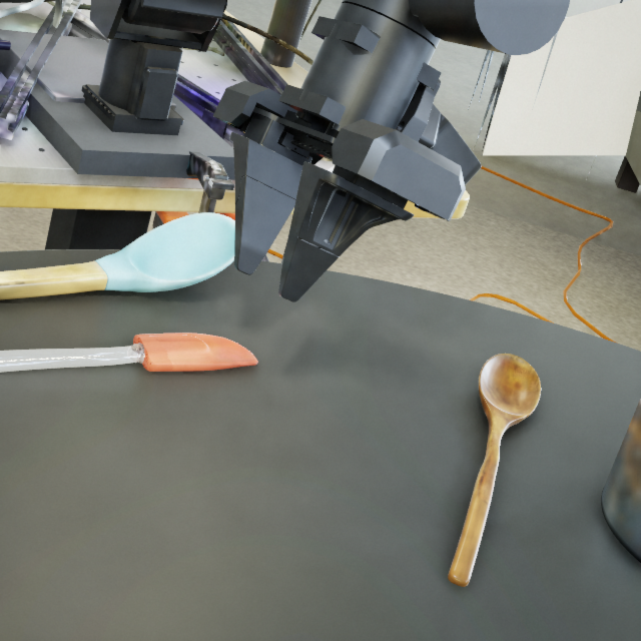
Camera distance of the teal utensil @ 202,234? Answer in inches. Roughly is fine.
Around 33 inches.
Of the small brown wooden spoon @ 498,385 and the surface at 282,17, which lies nearer to the camera?
The small brown wooden spoon @ 498,385.
How far away does the red orange spatula @ 179,345 sit from the point where this was shot? Answer in inches. Roughly is fine.
Around 30 inches.
How far off is the surface at 250,597 from whoever took this picture? Answer in inches. Roughly is fine.
Around 23 inches.
How much distance separates the camera from the surface at 472,43? Answer in inches. Roughly is fine.
Around 26 inches.
Does the surface at 434,468 sit beyond the 20 inches mark from the camera? (Y/N)
Y.
i need the depth for the surface at 572,397
Answer in inches. Roughly is fine.
Around 34 inches.
